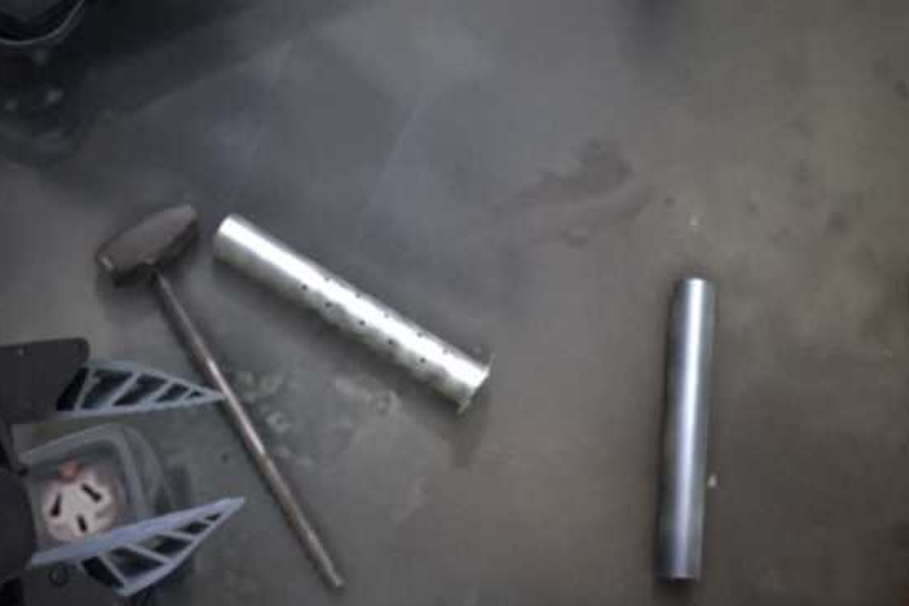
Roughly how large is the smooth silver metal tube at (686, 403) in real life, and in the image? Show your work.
True size ≈ 15.7 cm
Edges: (677, 577), (693, 278)
Apparent size = √((693 − 677)² + (577 − 278)²) = 299 px
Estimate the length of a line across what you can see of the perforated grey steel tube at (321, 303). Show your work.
True size ≈ 15.1 cm
Edges: (211, 242), (479, 390)
Apparent size = √((479 − 211)² + (390 − 242)²) = 306 px
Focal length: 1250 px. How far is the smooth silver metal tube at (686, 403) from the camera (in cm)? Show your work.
Distance from the camera = focal length × true size ÷ apparent size = 1250 × 15.7 ÷ 299 = 65.6 cm
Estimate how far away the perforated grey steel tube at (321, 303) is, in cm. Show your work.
Distance from the camera = focal length × true size ÷ apparent size = 1250 × 15.1 ÷ 306 = 61.7 cm
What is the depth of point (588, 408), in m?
0.665
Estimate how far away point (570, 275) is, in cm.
67.4
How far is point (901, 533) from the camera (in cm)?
69.1
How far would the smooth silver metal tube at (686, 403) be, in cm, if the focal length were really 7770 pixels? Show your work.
Distance from the camera = focal length × true size ÷ apparent size = 7770 × 15.7 ÷ 299 = 408.0 cm
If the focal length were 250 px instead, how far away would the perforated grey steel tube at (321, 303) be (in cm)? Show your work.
Distance from the camera = focal length × true size ÷ apparent size = 250 × 15.1 ÷ 306 = 12.3 cm
